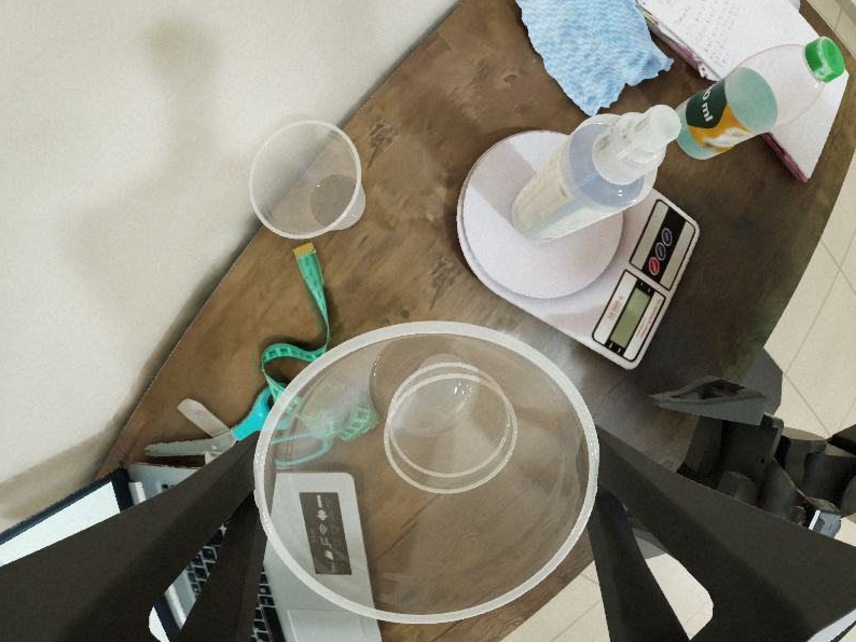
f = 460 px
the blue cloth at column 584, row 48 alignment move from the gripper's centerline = Right: 15.9 cm, up: 13.1 cm.
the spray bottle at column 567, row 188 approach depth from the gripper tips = 13.2 cm.
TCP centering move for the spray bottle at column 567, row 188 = Right: 7.2 cm, up: 3.6 cm.
